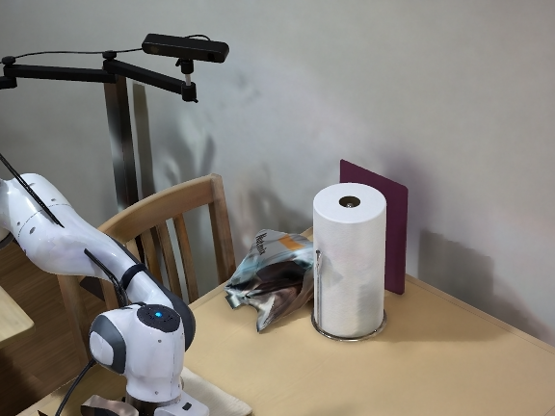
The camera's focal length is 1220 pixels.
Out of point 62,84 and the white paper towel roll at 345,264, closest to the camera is the white paper towel roll at 345,264.
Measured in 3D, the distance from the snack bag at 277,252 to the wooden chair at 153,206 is 0.3 metres.
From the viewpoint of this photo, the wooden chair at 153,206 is 2.7 metres away.
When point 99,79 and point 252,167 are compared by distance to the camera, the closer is point 99,79.
